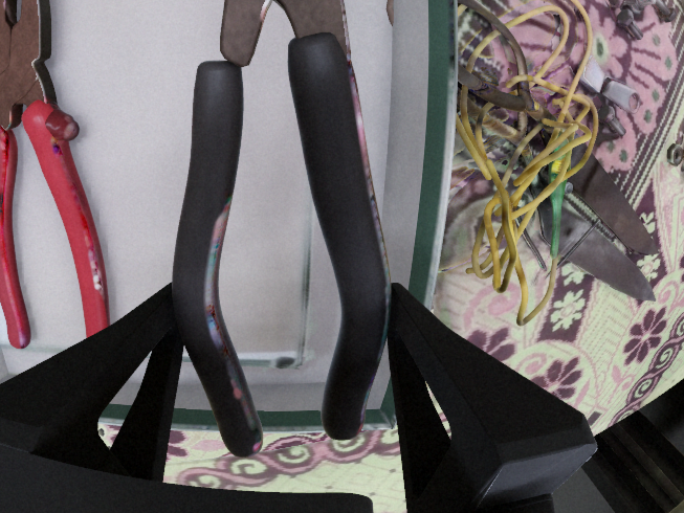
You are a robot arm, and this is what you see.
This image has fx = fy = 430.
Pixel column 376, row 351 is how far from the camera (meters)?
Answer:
0.128 m.
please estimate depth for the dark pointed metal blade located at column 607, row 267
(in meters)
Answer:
0.248 m.
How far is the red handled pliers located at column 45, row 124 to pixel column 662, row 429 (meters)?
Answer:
1.871 m.
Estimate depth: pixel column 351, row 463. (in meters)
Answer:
0.276 m.
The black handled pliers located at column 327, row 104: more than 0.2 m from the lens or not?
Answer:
No.
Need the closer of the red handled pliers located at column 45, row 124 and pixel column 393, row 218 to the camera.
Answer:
The red handled pliers located at column 45, row 124.
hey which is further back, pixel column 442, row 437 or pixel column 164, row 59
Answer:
Pixel column 164, row 59.
